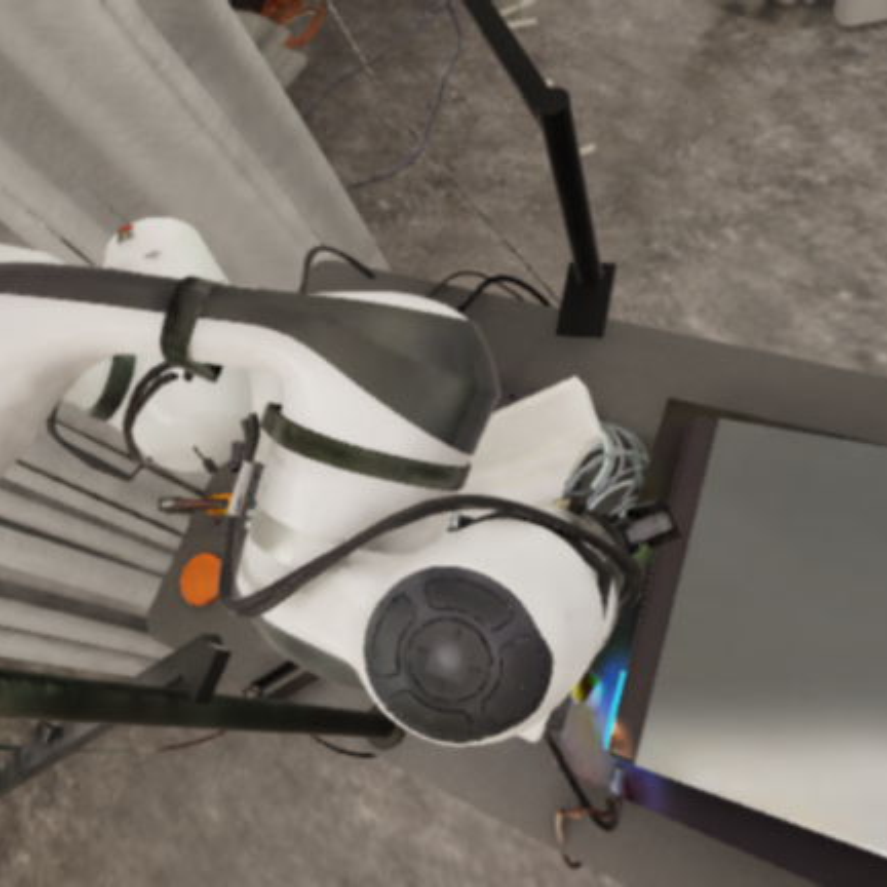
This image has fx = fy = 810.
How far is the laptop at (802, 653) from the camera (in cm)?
71.3
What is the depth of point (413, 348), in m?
0.346
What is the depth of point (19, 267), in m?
0.366
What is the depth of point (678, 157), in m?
2.096
